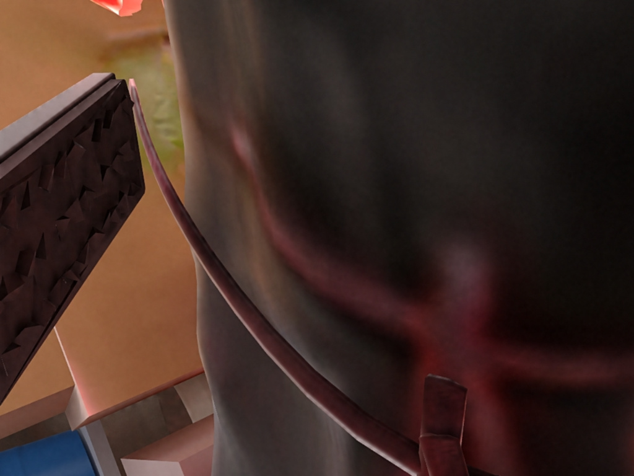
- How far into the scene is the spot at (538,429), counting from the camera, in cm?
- Roughly 8.5 cm.
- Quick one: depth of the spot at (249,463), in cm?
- Roughly 15.3 cm.
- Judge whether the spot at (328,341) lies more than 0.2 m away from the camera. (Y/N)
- N.
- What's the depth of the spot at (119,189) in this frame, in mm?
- Roughly 90 mm.
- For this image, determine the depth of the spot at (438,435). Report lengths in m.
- Roughly 0.062 m.
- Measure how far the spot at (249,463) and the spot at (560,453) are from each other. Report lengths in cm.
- Roughly 8.9 cm.
